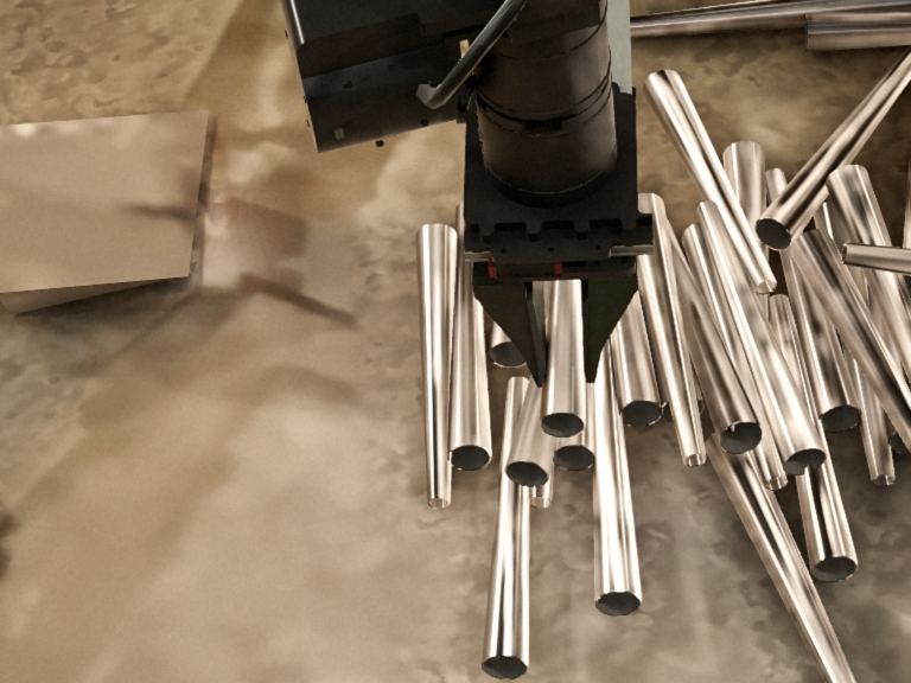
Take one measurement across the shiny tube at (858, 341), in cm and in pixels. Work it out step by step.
Actual span ≈ 1.7 cm
Endpoints: (847, 348), (878, 329)
Span in the image = sqrt((878 - 847)^2 + (348 - 329)^2) = 36 px
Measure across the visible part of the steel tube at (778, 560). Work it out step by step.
Actual span ≈ 1.6 cm
Endpoints: (766, 567), (798, 550)
Span in the image = sqrt((798 - 766)^2 + (567 - 550)^2) = 36 px
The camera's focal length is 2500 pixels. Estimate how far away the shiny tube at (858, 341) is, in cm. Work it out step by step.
Depth = focal length * actual span / span in the image = 2500 * 1.7 / 36 = 118.1 cm
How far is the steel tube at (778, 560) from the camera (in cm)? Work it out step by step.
Depth = focal length * actual span / span in the image = 2500 * 1.6 / 36 = 111.1 cm
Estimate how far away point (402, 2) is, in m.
0.966
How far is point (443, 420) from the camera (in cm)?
117.0
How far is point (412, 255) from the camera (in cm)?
125.0
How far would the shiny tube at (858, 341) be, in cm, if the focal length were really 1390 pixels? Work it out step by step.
Depth = focal length * actual span / span in the image = 1390 * 1.7 / 36 = 65.6 cm
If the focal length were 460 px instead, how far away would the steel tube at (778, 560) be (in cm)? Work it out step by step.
Depth = focal length * actual span / span in the image = 460 * 1.6 / 36 = 20.4 cm
